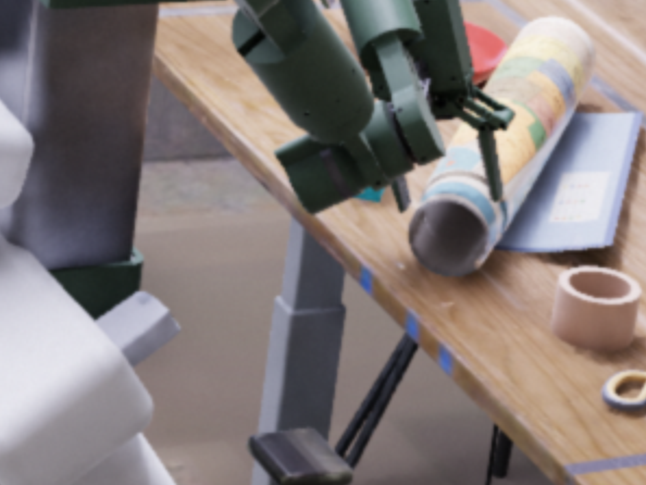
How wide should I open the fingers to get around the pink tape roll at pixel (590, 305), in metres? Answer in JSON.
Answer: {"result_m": 0.08}
